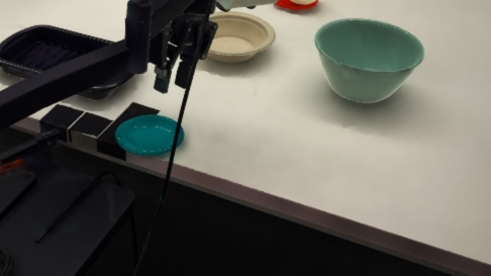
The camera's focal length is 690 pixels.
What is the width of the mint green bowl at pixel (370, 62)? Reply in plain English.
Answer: The physical width of the mint green bowl at pixel (370, 62) comes out to 0.151 m.
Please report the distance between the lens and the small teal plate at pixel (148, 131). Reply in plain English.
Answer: Along the camera's viewing axis, the small teal plate at pixel (148, 131) is 1.029 m out.
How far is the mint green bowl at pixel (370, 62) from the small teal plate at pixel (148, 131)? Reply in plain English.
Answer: The distance from the mint green bowl at pixel (370, 62) to the small teal plate at pixel (148, 131) is 0.409 m.
